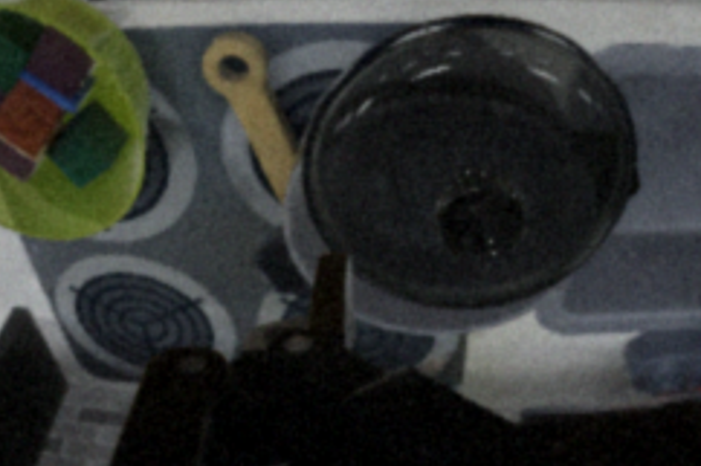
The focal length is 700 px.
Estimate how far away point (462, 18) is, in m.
0.222
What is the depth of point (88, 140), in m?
0.292
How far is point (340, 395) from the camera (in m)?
0.098
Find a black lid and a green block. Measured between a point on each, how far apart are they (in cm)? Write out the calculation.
Black lid: at (456, 117), depth ≈ 22.5 cm
Green block: at (85, 149), depth ≈ 29.4 cm
Gap across the image ≈ 15.6 cm
Depth gap = 29.4 - 22.5 = 6.9 cm
Straight-line distance = sqrt(gap across the image^2 + depth gap^2) = sqrt(15.6^2 + 6.9^2) = 17.1 cm
